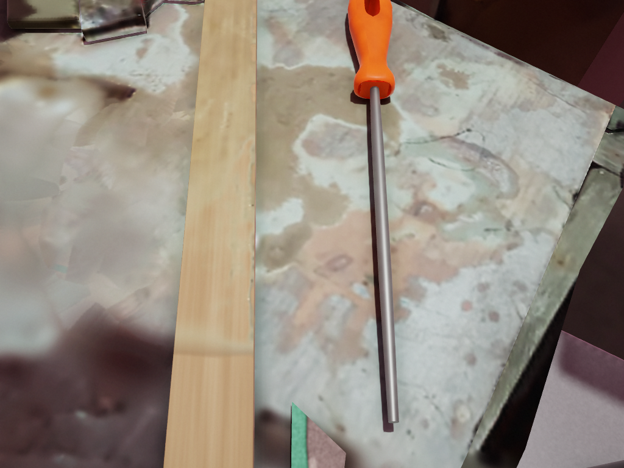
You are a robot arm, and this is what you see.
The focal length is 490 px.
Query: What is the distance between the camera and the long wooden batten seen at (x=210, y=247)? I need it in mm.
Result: The long wooden batten seen at (x=210, y=247) sits about 254 millimetres away.
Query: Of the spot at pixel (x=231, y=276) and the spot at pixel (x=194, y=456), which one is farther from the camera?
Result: Looks like the spot at pixel (x=231, y=276).
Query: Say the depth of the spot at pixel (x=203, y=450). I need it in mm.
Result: About 207 millimetres from the camera.
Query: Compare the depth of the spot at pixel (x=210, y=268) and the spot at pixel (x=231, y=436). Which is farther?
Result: Looks like the spot at pixel (x=210, y=268).
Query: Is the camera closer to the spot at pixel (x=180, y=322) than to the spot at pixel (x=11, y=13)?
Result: Yes
